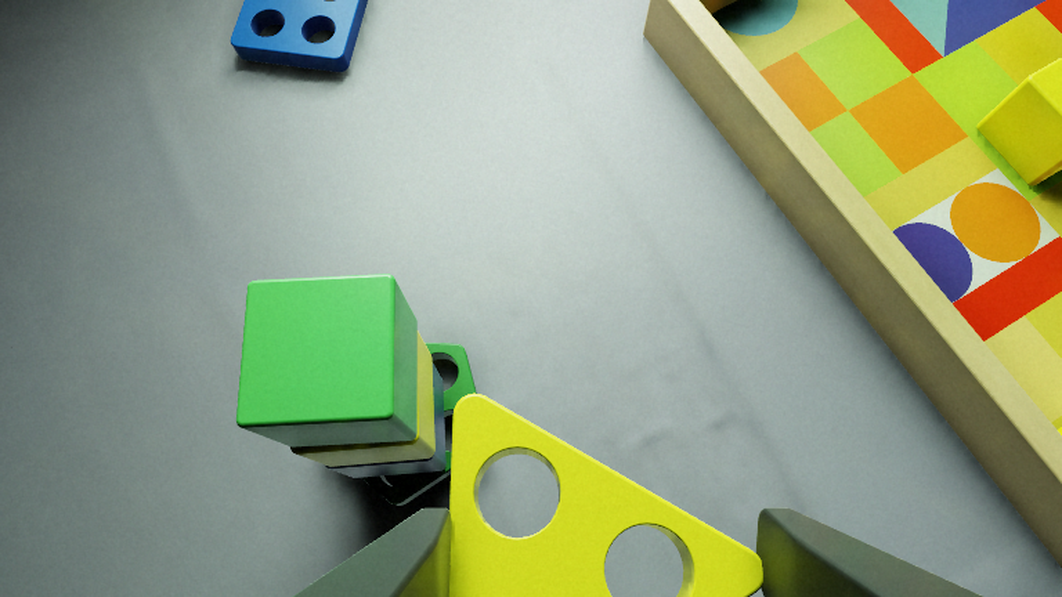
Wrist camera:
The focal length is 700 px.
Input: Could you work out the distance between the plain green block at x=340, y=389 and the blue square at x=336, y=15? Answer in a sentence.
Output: My estimate is 190mm.
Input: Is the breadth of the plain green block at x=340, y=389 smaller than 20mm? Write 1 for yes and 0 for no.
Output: 0
